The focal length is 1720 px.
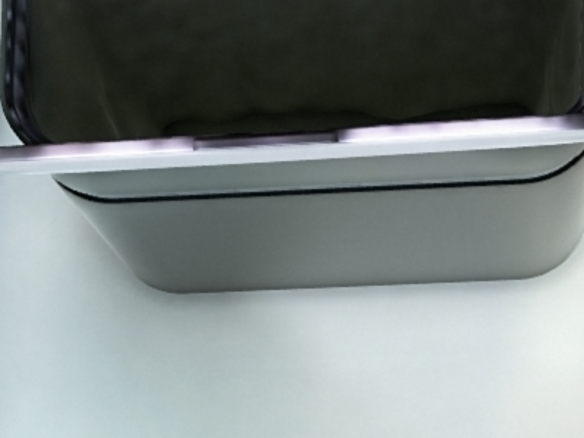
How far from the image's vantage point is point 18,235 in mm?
904

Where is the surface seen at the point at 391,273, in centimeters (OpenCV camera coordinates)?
(4.9, 2.7, 84.7)

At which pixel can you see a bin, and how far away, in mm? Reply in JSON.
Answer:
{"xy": [221, 138], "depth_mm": 556}

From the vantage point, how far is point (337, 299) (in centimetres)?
87.5

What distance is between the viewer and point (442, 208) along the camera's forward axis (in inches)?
29.20

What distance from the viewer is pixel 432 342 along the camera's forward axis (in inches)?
33.98

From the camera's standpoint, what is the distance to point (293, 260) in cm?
82.0

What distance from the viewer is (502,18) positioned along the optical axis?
802 mm

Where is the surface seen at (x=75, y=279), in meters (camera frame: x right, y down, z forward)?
(-0.112, 0.031, 0.894)

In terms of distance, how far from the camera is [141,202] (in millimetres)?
728

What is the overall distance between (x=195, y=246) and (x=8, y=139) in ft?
0.566

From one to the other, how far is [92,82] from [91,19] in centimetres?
2.9

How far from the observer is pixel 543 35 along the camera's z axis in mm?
803
